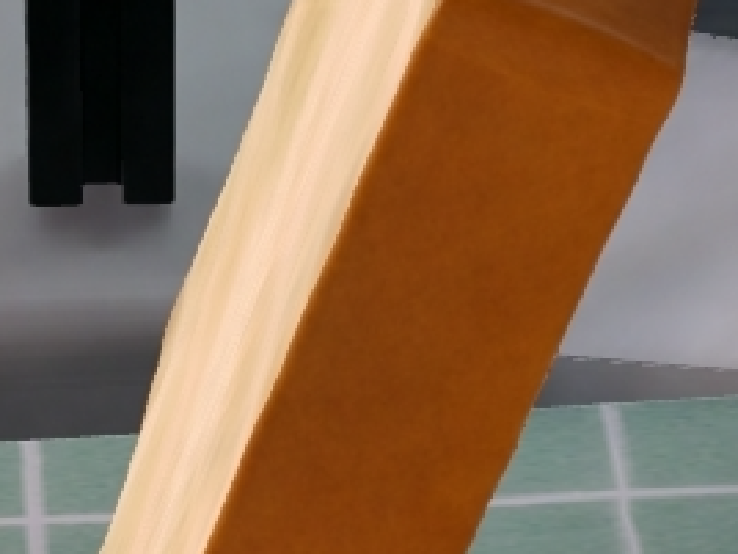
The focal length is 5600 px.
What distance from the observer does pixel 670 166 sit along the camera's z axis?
3.616 feet

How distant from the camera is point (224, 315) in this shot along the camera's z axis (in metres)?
0.428

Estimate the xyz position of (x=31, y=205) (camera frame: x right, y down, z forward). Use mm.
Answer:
(-68, -15, 1136)

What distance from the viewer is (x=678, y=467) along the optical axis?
902mm

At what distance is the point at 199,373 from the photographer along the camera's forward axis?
0.429m

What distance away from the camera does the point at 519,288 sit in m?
0.343

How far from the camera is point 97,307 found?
43.80 inches

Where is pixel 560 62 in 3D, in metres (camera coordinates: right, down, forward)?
(0.011, -0.013, 0.334)

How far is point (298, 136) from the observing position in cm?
41.8

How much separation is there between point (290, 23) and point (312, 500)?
111 mm

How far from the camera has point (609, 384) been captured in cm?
106.7

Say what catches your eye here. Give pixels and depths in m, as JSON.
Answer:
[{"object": "toasted bread", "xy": [554, 9], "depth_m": 0.335}]

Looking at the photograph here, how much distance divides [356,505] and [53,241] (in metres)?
0.778

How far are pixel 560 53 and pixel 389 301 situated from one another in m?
0.021
